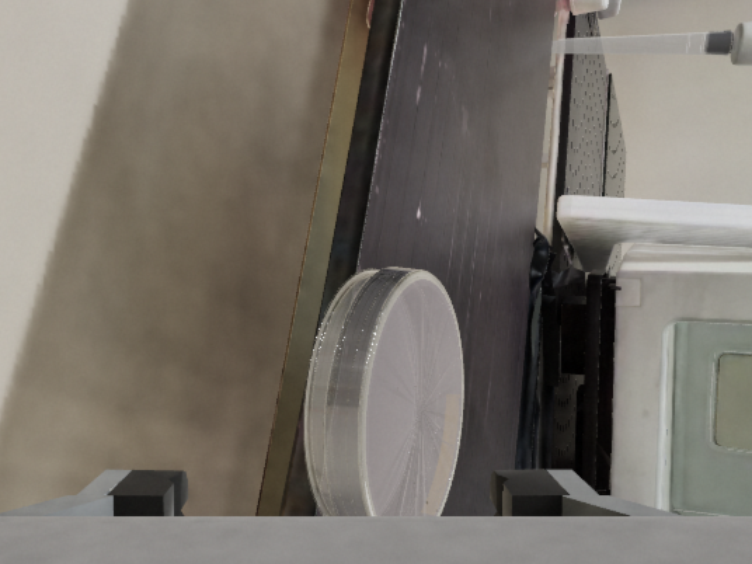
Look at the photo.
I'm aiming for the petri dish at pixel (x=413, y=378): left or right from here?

Right

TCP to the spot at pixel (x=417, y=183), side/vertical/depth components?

3.0 centimeters to the right / 7.8 centimeters up / 15.2 centimeters forward

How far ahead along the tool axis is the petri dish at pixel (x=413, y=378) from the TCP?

9.4 centimeters

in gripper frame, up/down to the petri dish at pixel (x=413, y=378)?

0.8 centimeters up

